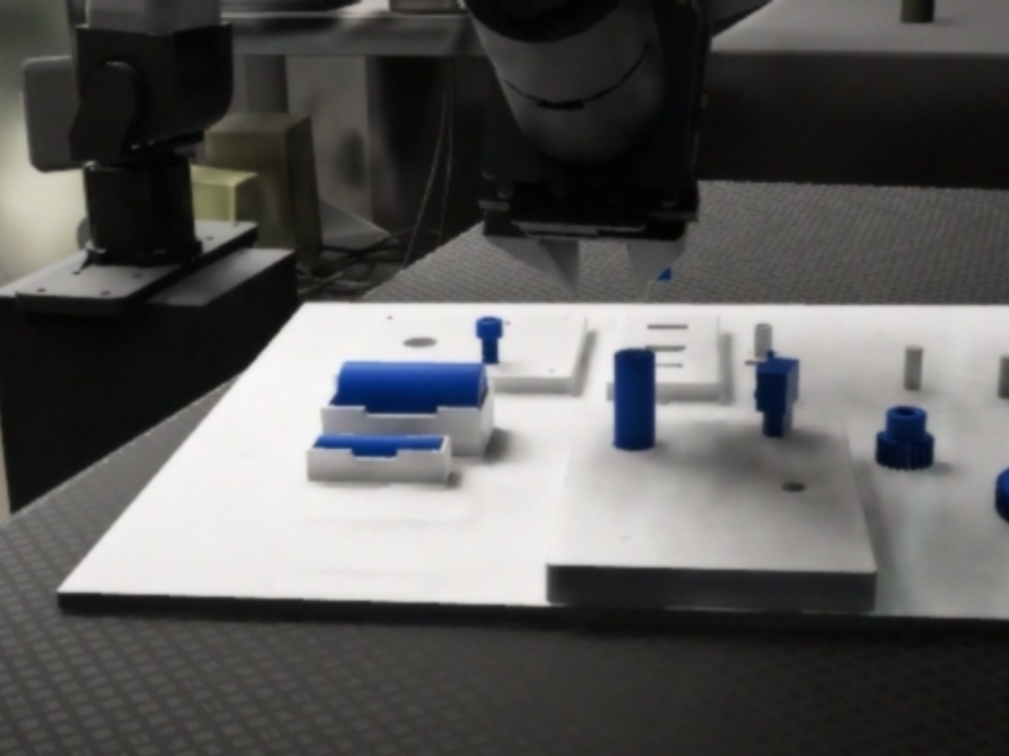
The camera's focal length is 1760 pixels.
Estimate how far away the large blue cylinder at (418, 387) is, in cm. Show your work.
True span: about 6.1 cm
Endpoints: (336, 387), (485, 387)
Span in pixels = 485 - 336 = 149 px
Distance from the camera = focal length * true span / span in pixels = 1760 * 6.1 / 149 = 72.1 cm
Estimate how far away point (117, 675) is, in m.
0.55
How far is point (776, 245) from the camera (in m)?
1.08
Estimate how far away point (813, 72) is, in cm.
209.2
